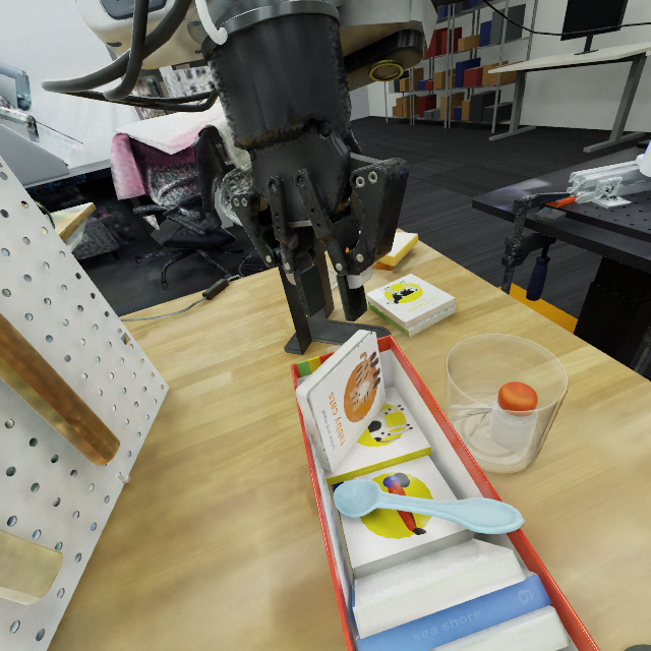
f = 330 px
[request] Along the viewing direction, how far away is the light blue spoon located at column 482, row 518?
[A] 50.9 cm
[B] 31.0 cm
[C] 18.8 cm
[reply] C
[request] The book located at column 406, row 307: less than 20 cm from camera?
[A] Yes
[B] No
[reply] B
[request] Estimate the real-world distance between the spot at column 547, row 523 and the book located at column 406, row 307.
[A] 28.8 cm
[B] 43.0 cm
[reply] A
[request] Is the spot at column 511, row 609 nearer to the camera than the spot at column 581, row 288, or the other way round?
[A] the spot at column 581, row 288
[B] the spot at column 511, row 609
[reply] B
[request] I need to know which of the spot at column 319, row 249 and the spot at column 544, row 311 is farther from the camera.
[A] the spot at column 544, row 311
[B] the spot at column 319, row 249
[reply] A
